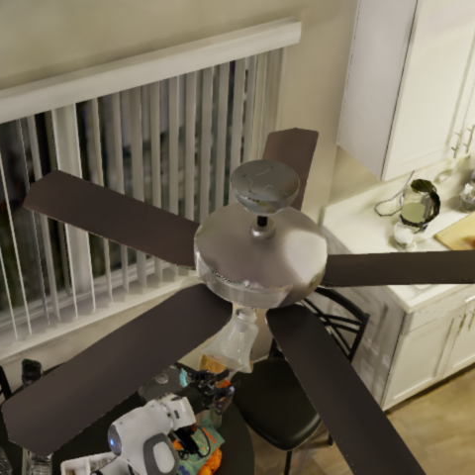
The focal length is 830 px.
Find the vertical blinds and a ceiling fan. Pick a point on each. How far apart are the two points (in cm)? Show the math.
Vertical blinds: pixel (236, 42), depth ≈ 297.7 cm
Ceiling fan: pixel (289, 260), depth ≈ 177.3 cm
Gap in the image plane ≈ 75.6 cm
Depth gap = 297.7 - 177.3 = 120.4 cm
Straight-line distance = sqrt(gap in the image plane^2 + depth gap^2) = sqrt(75.6^2 + 120.4^2) = 142.2 cm
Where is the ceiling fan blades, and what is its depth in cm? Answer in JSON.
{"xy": [198, 312], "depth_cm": 180.0}
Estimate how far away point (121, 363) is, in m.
1.695
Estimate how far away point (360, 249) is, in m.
3.884
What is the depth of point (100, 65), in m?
2.781
